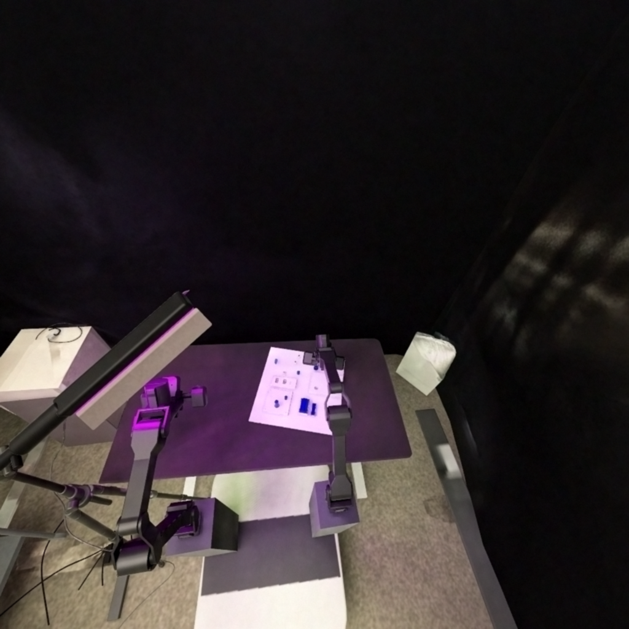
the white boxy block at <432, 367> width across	0.32 metres
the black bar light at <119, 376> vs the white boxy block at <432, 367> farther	the white boxy block
